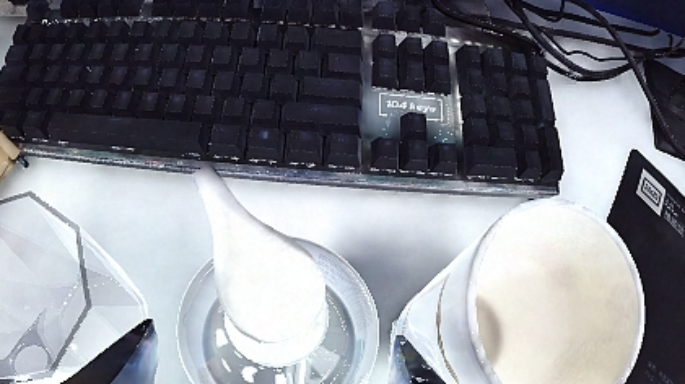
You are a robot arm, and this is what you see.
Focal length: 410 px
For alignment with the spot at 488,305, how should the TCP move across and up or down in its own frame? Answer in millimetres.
right by 118 mm, down by 83 mm
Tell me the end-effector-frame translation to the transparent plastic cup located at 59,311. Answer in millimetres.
left by 146 mm, down by 81 mm, forward by 86 mm
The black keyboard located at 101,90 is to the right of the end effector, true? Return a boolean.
false
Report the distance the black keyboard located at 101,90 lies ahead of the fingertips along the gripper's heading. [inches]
roughly 7.1 in
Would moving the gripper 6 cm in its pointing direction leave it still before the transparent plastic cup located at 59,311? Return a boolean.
true
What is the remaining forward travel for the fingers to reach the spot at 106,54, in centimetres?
roughly 19.6 cm
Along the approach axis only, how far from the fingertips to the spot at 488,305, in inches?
roughly 4.2 in
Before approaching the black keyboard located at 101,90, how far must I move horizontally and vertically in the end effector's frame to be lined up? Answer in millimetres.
left by 138 mm, up by 36 mm
